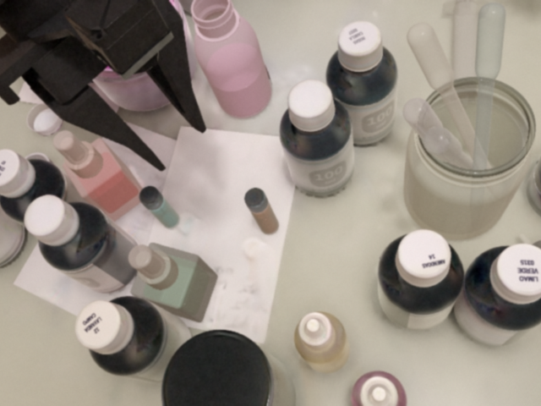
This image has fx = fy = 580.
| depth at the small amber vial located at <267, 225> | 41.2 cm. |
| camera depth of the pipette located at <440, 137> | 27.7 cm. |
| the spot at pixel <236, 329> depth (from camera) | 40.8 cm. |
| camera-to-spot at pixel <180, 238> distance | 44.1 cm. |
| distance the pipette located at <440, 137> to the small amber vial located at <267, 225> | 16.5 cm. |
| the spot at pixel <24, 18> distance from viewpoint | 25.7 cm. |
| the spot at pixel <351, 24> / the spot at pixel <24, 18> distance | 19.8 cm. |
